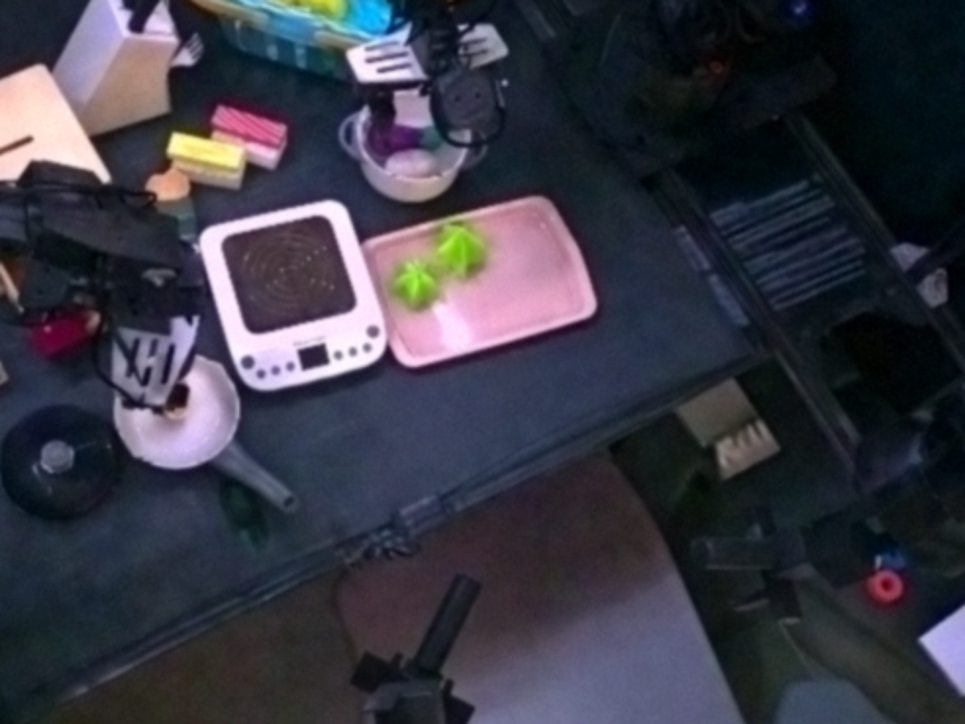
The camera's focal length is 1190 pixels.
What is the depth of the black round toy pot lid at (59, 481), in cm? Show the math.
Actual size ≈ 11.7 cm
Edge pixels: (59, 404), (59, 523)
Size in pixels = 523 − 404 = 119 px
Distance = focal length × actual size ÷ size in pixels = 1190 × 11.7 ÷ 119 = 117.0 cm
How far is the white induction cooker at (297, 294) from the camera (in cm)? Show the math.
Actual size ≈ 15.4 cm
Edge pixels: (219, 317), (368, 274)
Size in pixels = √((368 − 219)² + (317 − 274)²) = 155 px
Distance = focal length × actual size ÷ size in pixels = 1190 × 15.4 ÷ 155 = 118.2 cm
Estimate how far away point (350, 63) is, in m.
1.098
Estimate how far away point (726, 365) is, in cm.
121.5
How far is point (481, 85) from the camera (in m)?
1.052
